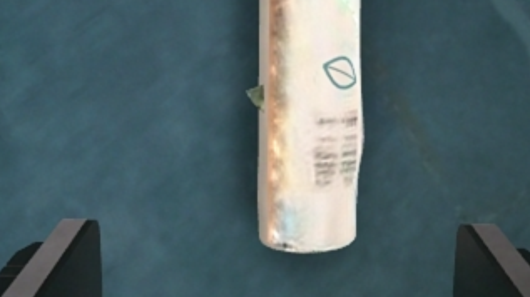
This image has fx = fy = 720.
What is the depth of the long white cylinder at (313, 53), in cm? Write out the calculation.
Physical span ~ 3.7 cm
Endpoints: (259, 54), (359, 53)
Span in pixels = sqrt((359 - 259)**2 + (54 - 53)**2) = 100 px
Distance = focal length * physical span / span in pixels = 720 * 3.7 / 100 = 26.6 cm
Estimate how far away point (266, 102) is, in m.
0.266
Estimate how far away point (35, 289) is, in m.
0.116
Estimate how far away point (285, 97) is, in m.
0.259
